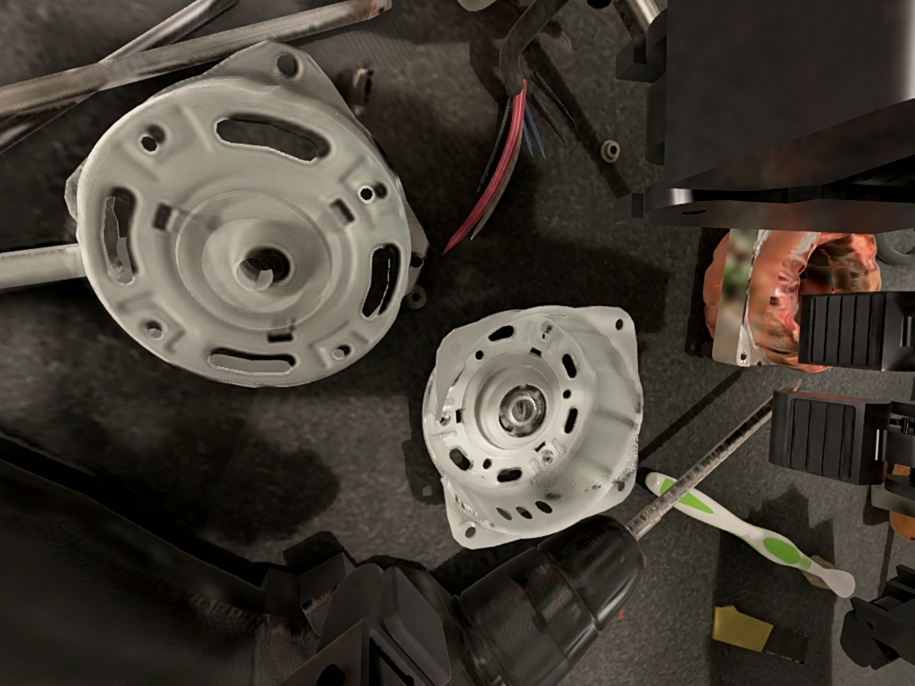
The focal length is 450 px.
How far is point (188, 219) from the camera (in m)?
0.101
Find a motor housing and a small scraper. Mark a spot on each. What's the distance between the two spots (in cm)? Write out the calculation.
Motor housing: at (507, 429), depth: about 17.2 cm
Small scraper: at (726, 620), depth: about 25.5 cm
Gap across the image: about 18.4 cm
Depth gap = 25.5 - 17.2 = 8.3 cm
Distance = sqrt(gap across the image^2 + depth gap^2) = sqrt(18.4^2 + 8.3^2) = 20.2 cm
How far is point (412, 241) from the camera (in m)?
0.142
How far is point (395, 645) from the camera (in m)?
0.081
